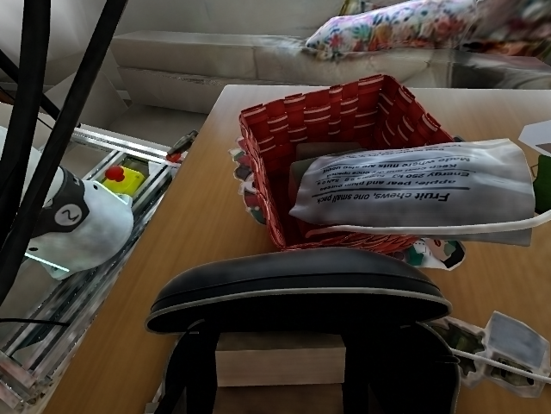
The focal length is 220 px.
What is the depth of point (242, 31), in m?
1.45
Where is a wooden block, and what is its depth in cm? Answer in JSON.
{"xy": [263, 351], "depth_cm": 12.7}
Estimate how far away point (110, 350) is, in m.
0.17
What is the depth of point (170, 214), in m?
0.24
